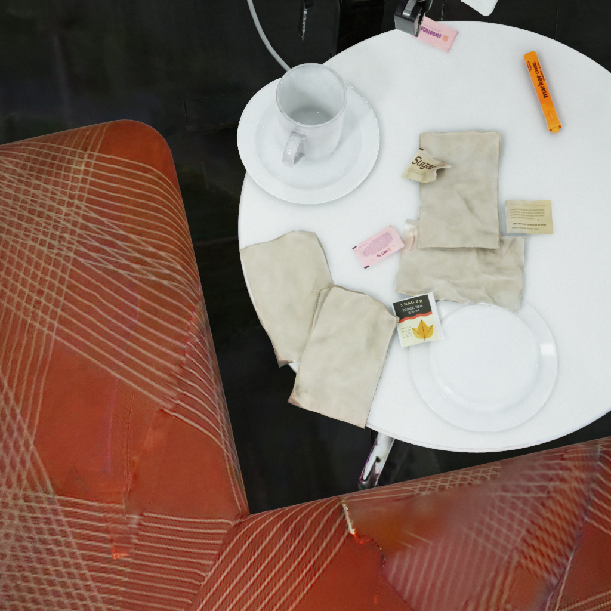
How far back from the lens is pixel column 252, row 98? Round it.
6 ft

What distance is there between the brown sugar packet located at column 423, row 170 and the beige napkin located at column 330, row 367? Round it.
1 ft

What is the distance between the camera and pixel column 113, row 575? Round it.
6 ft

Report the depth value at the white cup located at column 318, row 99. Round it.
6 ft

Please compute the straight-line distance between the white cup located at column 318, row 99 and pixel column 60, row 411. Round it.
2 ft

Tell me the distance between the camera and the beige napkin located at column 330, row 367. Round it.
6 ft

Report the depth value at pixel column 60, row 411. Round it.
6 ft

